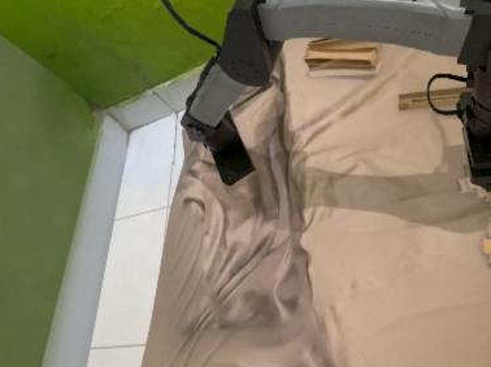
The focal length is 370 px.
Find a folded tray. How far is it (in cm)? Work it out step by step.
Location: (322, 56)
Edges: (302, 57), (375, 57)
Size in pixels = 375 - 302 = 73 px
True size ~ 13.7 cm
Depth = focal length * true size / size in pixels = 370 * 13.7 / 73 = 69.4 cm
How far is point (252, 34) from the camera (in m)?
0.367
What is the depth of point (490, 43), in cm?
29.6
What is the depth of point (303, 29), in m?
0.362
